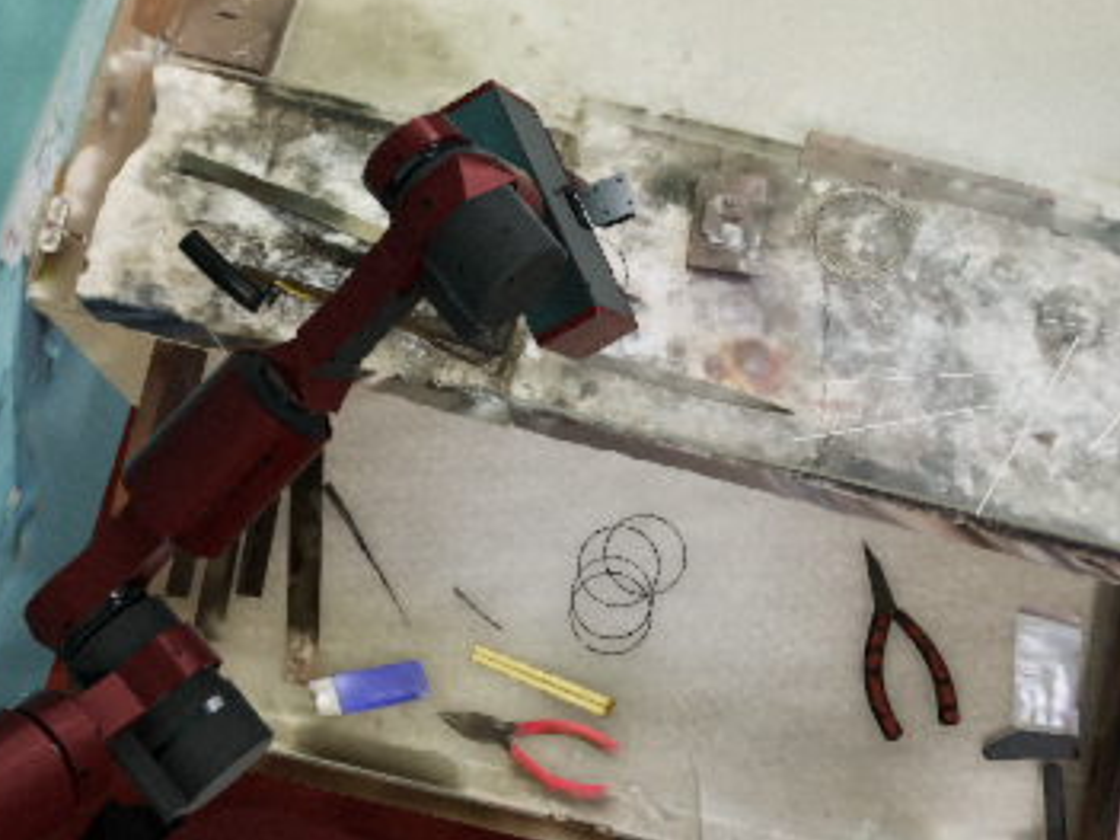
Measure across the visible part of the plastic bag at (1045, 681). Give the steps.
Actual size: about 8.7 cm
Endpoints: (1044, 730), (1049, 607)
Size in pixels = sqrt((1049 - 1044)^2 + (730 - 607)^2) = 123 px
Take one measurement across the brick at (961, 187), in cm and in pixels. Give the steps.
Actual size: about 17.1 cm
Endpoints: (804, 147), (1055, 211)
Size in pixels = sqrt((1055 - 804)^2 + (211 - 147)^2) = 259 px
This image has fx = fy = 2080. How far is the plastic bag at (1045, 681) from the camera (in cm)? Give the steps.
Distance from the camera = focal length * actual size / size in pixels = 2080 * 8.7 / 123 = 147.1 cm
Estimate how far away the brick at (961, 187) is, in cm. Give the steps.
Distance from the camera = focal length * actual size / size in pixels = 2080 * 17.1 / 259 = 137.3 cm
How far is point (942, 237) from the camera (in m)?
1.377
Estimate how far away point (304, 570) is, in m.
1.550
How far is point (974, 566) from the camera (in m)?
1.509
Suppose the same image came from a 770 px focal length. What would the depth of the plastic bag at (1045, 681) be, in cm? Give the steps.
Distance from the camera = focal length * actual size / size in pixels = 770 * 8.7 / 123 = 54.5 cm
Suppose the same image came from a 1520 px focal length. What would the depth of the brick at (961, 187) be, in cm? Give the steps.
Distance from the camera = focal length * actual size / size in pixels = 1520 * 17.1 / 259 = 100.4 cm
